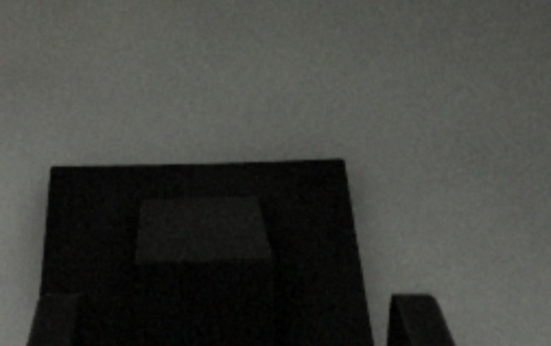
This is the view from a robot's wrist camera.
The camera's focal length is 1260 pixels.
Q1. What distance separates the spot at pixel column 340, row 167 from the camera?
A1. Approximately 28 centimeters.

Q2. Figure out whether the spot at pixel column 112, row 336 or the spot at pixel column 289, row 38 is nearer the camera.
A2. The spot at pixel column 112, row 336.

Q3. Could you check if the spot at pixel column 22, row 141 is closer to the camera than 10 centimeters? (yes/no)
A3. No.

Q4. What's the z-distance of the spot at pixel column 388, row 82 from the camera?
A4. Approximately 31 centimeters.

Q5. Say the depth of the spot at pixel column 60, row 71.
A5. Approximately 31 centimeters.

